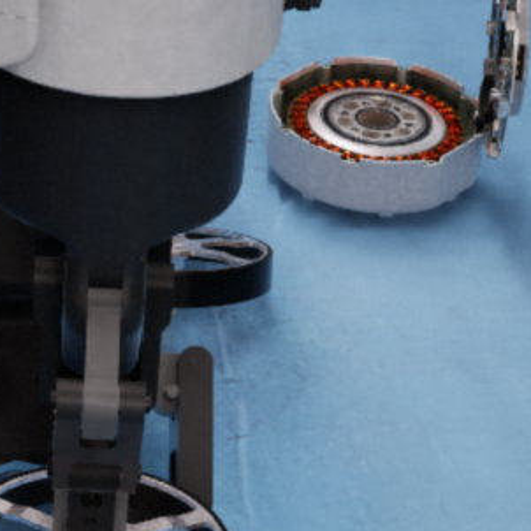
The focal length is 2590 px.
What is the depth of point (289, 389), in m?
1.026
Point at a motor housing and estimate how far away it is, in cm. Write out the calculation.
Pixel: (431, 120)
Opposite edges: (274, 168), (525, 83)
Span in pixels = sqrt((525 - 274)^2 + (168 - 83)^2) = 265 px
True span ≈ 12.0 cm
Depth = focal length * true span / span in pixels = 2590 * 12.0 / 265 = 117.3 cm
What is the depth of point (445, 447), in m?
1.004
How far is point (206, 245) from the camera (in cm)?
105.5
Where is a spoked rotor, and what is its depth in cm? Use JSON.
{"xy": [169, 498], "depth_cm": 83.4}
